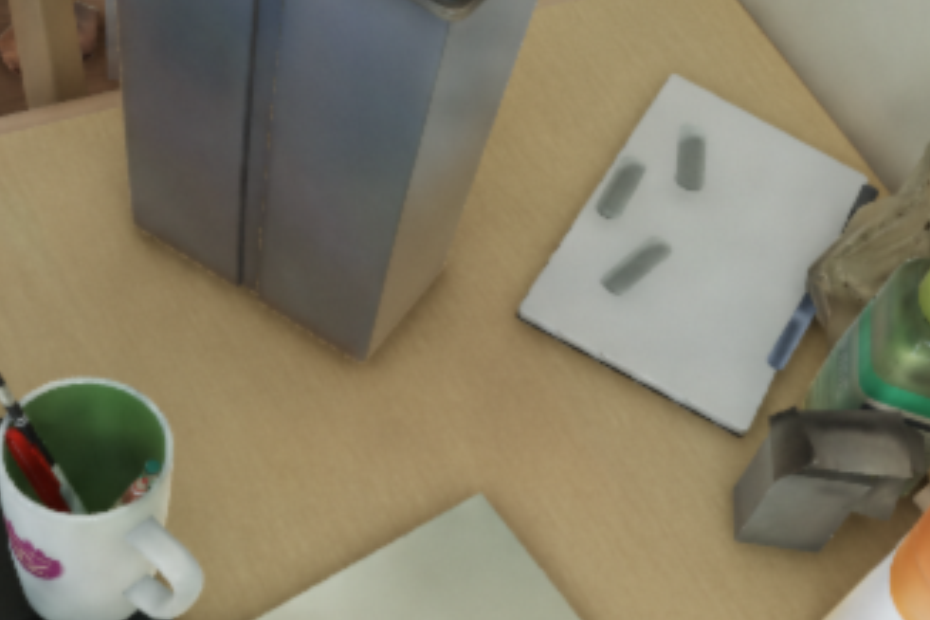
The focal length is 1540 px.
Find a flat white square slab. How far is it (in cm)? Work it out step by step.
Position in the image: (703, 231)
Opposite edges: (591, 193), (812, 312)
Size in the image = √((812 - 591)² + (312 - 193)²) = 251 px
Actual size ≈ 19.3 cm
Depth = focal length · actual size / size in the image = 1540 · 19.3 / 251 = 118.4 cm
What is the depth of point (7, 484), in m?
0.763
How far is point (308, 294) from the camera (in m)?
1.017
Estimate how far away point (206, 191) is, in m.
0.985
